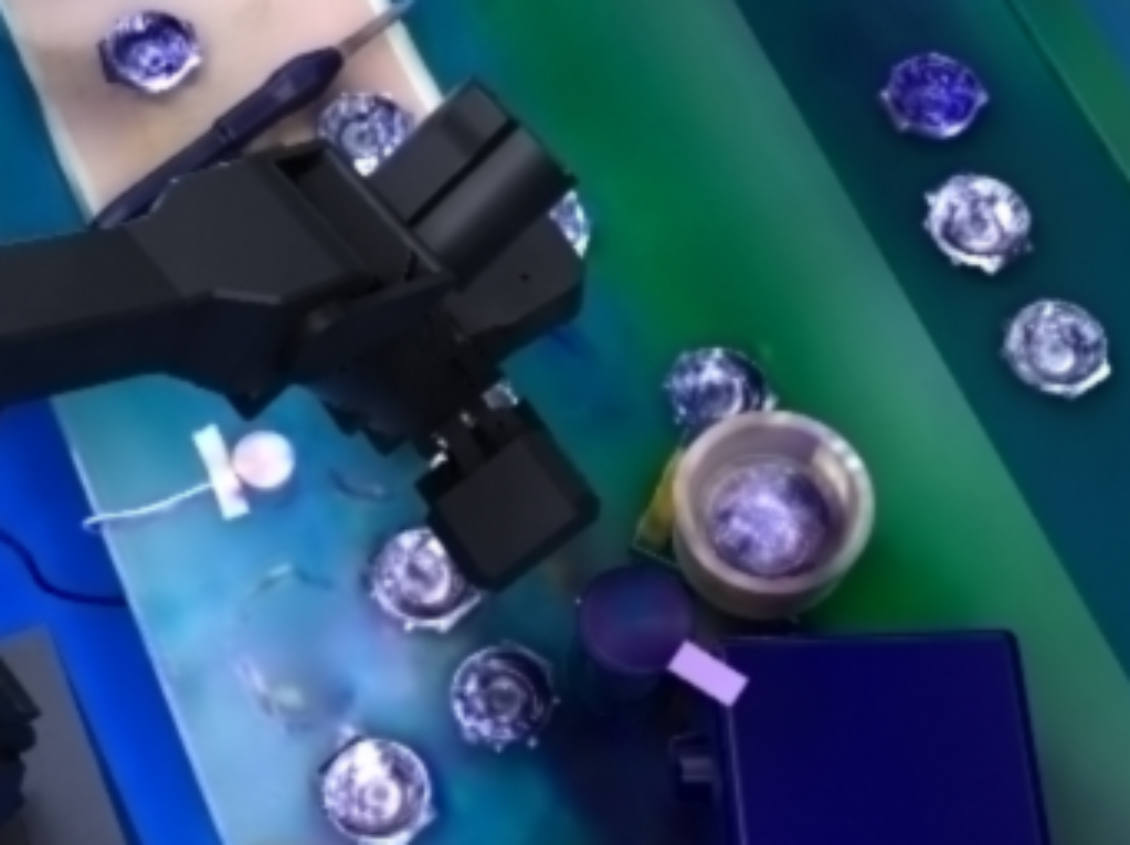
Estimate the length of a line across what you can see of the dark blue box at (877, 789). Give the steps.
Real size ≈ 14.3 cm
Endpoints: (673, 796), (1040, 785)
Apparent size = √((1040 − 673)² + (796 − 785)²) = 367 px
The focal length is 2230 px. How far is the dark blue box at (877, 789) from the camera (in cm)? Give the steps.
Depth = focal length × real size / apparent size = 2230 × 14.3 / 367 = 86.9 cm
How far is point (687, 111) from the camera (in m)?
1.109
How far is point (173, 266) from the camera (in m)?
0.719
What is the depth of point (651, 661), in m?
0.923
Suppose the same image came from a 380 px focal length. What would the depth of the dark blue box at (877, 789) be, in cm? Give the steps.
Depth = focal length × real size / apparent size = 380 × 14.3 / 367 = 14.8 cm
